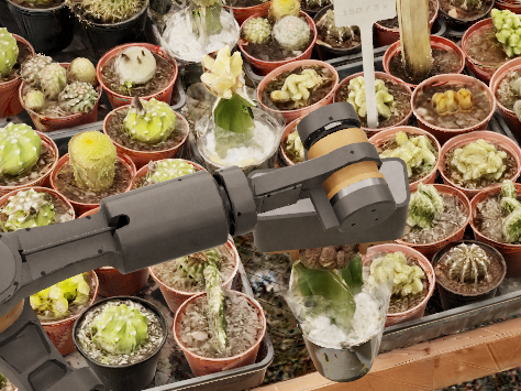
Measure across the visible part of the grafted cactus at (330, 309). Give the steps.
Actual span ~ 10.3 cm
Edge pixels: (286, 301), (385, 320)
Span in the image = sqrt((385 - 286)**2 + (320 - 301)**2) = 101 px
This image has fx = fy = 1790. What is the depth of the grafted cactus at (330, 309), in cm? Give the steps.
Distance from the camera = focal length * actual span / span in the image = 1790 * 10.3 / 101 = 182.5 cm
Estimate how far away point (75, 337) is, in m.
1.892
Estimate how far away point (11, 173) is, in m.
2.063
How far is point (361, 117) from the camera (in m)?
2.125
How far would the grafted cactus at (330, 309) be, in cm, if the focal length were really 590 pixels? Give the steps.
Distance from the camera = focal length * actual span / span in the image = 590 * 10.3 / 101 = 60.2 cm
